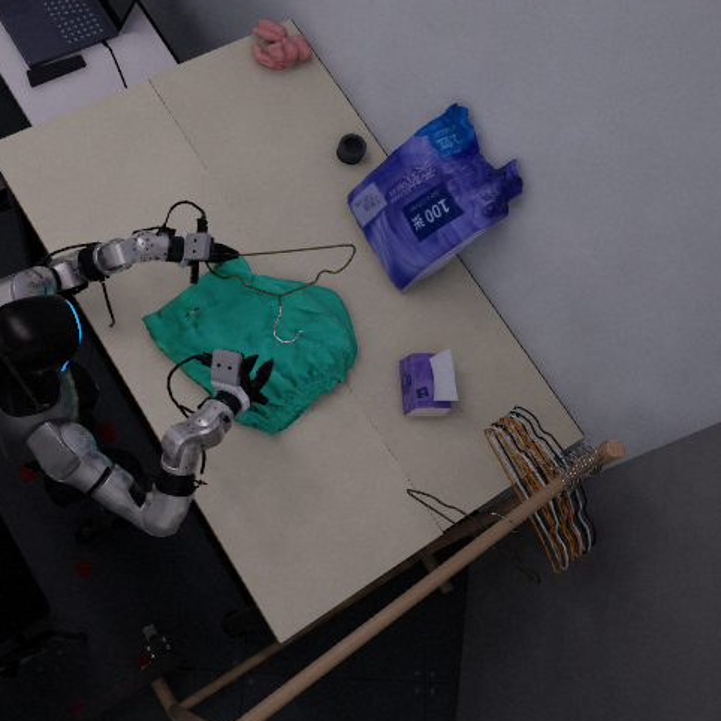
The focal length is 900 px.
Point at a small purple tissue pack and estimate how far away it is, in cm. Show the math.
Location: (422, 385)
Edge pixels: (424, 353), (431, 415)
Span in the image = √((431 − 424)² + (415 − 353)²) = 62 px
Real span ≈ 13.1 cm
Depth = focal length × real span / span in the image = 900 × 13.1 / 62 = 190.2 cm
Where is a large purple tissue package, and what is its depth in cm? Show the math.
Location: (404, 210)
Edge pixels: (396, 148), (471, 241)
Span in the image = √((471 − 396)² + (241 − 148)²) = 119 px
Real span ≈ 24.9 cm
Depth = focal length × real span / span in the image = 900 × 24.9 / 119 = 188.3 cm
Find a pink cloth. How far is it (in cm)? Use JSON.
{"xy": [281, 48], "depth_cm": 208.3}
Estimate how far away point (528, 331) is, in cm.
195.1
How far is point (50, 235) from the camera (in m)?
1.888
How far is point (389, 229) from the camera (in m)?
1.919
